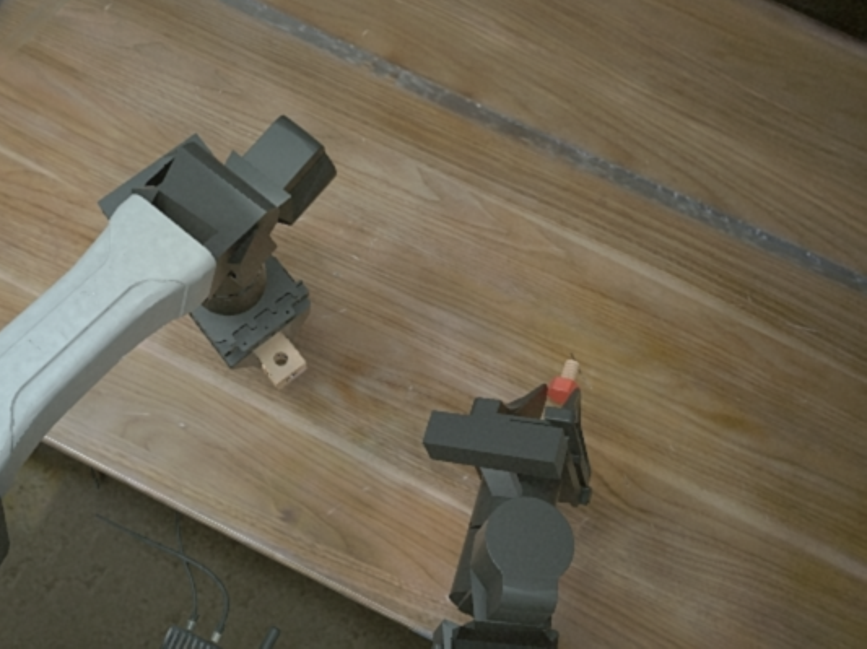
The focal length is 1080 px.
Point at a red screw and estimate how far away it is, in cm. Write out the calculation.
Pixel: (558, 386)
Opposite edges: (552, 400), (578, 367)
Size in pixels = √((578 - 552)² + (400 - 367)²) = 42 px
Real size ≈ 3.5 cm
Depth = focal length · real size / size in pixels = 1080 · 3.5 / 42 = 90.0 cm
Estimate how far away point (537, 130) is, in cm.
106.9
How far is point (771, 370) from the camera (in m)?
1.02
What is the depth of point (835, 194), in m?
1.08
